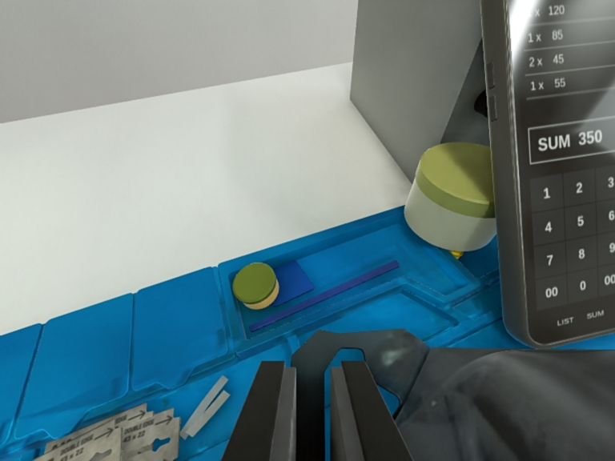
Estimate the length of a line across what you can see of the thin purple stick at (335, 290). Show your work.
True size ≈ 9.1 cm
Opposite edges: (249, 329), (398, 262)
Apparent size = √((398 - 249)² + (329 - 262)²) = 163 px
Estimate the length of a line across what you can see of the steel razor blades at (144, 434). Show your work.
True size ≈ 2.4 cm
Opposite edges: (122, 434), (180, 434)
Apparent size = 180 - 122 = 58 px
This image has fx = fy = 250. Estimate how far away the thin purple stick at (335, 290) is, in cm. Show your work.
Depth = focal length × true size / apparent size = 250 × 9.1 / 163 = 14.0 cm
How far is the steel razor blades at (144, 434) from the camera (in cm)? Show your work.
Depth = focal length × true size / apparent size = 250 × 2.4 / 58 = 10.3 cm
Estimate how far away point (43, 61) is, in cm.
82.5
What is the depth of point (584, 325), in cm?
11.3
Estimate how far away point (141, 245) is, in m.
0.17
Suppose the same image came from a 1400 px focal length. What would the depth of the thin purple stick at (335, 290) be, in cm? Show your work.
Depth = focal length × true size / apparent size = 1400 × 9.1 / 163 = 78.2 cm
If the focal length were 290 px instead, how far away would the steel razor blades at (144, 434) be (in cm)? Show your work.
Depth = focal length × true size / apparent size = 290 × 2.4 / 58 = 12.0 cm
